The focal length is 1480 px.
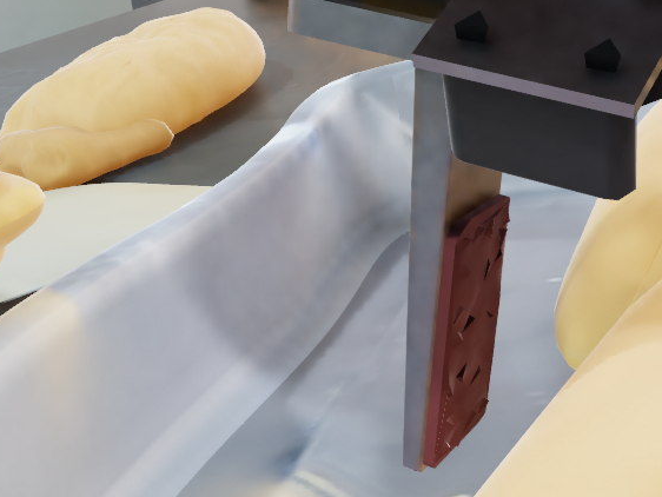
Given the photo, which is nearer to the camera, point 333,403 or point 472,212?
point 472,212

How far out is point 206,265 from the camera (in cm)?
35.3

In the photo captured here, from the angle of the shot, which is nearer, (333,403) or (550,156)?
(550,156)

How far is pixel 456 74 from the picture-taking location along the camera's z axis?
0.17 meters

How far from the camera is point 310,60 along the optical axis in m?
0.70

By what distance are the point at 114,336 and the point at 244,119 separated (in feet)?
1.00

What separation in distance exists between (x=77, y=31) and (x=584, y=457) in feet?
2.21

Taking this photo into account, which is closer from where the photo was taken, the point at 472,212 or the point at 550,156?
the point at 550,156

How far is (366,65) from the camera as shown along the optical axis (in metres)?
0.68

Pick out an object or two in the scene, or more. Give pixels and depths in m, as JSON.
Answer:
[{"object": "elongated loaf", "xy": [87, 92], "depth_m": 0.556}]

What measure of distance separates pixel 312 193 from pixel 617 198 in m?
0.24

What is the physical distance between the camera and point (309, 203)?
41.0cm

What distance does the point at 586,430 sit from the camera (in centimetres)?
22.1

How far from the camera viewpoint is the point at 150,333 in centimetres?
32.8

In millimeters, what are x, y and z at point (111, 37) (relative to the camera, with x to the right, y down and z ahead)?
(-120, -116, 816)

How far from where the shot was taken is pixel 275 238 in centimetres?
38.7

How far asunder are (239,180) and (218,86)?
0.24 m

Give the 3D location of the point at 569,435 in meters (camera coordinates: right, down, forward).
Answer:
(0.036, 0.028, 0.221)
